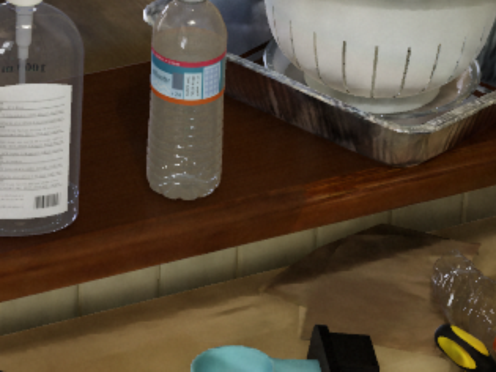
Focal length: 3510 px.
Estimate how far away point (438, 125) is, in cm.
303.9
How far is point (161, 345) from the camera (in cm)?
309.1
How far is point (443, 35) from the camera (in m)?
3.077
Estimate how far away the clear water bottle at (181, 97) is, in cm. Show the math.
True span ~ 6.1 cm
Edges: (151, 96), (223, 99)
Apparent span = sqrt((223 - 151)**2 + (99 - 96)**2) = 72 px
Depth = focal length * true span / apparent span = 3510 * 6.1 / 72 = 297.4 cm
